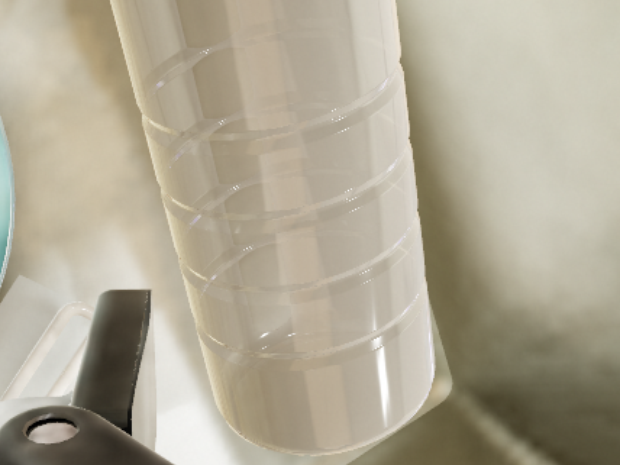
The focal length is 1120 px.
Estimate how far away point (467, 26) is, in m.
0.27
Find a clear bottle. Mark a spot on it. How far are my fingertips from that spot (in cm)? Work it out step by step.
Where the fingertips would meet: pixel (448, 312), depth ~ 16.7 cm
Clear bottle: pixel (219, 31), depth ~ 24.8 cm
Forward = object depth - fingertip depth = 24.8 - 16.7 = 8.1 cm
Right of the fingertips ~ -3.5 cm
Down from the fingertips ~ -6.3 cm
Total distance = sqrt(forward**2 + right**2 + down**2) = sqrt(8.1**2 + (-3.5)**2 + (-6.3)**2) = 10.8 cm
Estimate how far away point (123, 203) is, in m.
0.33
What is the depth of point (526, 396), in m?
0.36
